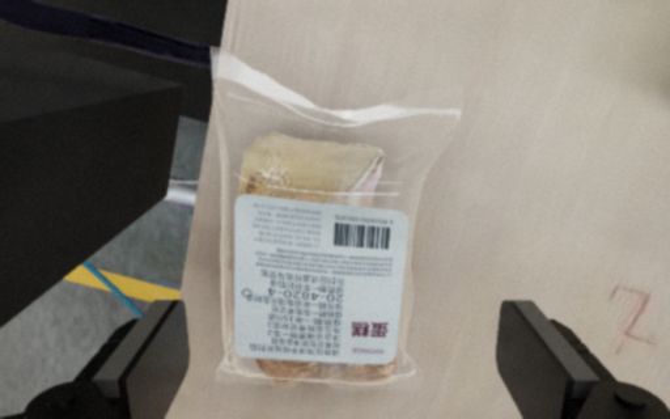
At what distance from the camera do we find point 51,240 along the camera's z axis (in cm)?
35.1

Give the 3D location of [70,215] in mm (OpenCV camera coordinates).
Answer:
(-203, 5, 368)

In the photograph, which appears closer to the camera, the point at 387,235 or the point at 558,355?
the point at 558,355

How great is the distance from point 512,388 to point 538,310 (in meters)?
0.021

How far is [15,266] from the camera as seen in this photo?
313mm

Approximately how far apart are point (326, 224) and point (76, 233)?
291 millimetres

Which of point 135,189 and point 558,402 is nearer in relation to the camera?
point 558,402

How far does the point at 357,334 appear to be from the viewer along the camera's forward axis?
194 mm

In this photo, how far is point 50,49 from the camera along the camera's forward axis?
757mm

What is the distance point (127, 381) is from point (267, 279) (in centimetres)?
9.5

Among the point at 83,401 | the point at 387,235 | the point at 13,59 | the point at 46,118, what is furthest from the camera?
the point at 13,59

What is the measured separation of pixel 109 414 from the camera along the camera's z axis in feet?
0.270

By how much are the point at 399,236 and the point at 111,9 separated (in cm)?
73.6

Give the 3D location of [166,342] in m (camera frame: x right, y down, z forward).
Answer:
(-0.041, 0.032, 0.116)

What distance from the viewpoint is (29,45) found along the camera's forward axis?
756 mm

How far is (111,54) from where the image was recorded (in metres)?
0.756

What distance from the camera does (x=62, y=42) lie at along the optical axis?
0.753 meters

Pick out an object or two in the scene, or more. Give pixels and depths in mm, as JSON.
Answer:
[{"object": "bread", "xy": [289, 287], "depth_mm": 187}]
